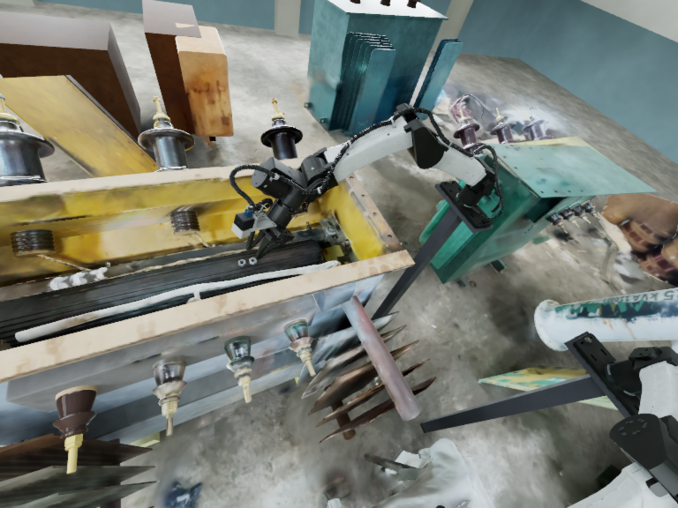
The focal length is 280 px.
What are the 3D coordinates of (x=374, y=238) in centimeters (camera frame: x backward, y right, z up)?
(-72.8, 9.2, 4.0)

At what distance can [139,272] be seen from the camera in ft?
2.245

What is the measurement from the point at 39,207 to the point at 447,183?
1045 millimetres

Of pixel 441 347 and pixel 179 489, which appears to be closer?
pixel 179 489

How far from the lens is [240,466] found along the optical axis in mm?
1141

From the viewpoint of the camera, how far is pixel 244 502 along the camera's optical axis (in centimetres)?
108.4

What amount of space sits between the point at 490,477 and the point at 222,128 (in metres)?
2.452

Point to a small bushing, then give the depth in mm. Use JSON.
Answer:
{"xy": [242, 354], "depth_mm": 539}

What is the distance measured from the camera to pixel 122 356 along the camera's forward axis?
0.468m

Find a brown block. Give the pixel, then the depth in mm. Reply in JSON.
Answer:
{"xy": [172, 48], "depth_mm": 1586}

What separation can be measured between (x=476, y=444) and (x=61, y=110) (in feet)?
7.913

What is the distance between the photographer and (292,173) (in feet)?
2.015

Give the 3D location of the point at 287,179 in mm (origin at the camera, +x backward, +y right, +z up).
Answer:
(-580, -106, 153)

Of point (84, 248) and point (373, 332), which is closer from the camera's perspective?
point (373, 332)

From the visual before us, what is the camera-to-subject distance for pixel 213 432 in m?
1.187

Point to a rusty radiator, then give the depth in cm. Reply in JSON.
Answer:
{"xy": [354, 348], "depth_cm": 70.2}

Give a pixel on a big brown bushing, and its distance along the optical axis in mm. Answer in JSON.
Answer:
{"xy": [282, 141], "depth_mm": 878}

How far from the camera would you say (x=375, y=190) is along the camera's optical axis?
2.321 m

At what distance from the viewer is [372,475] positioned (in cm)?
122.1

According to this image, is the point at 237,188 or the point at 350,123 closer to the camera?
the point at 237,188

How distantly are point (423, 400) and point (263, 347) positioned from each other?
1034 millimetres
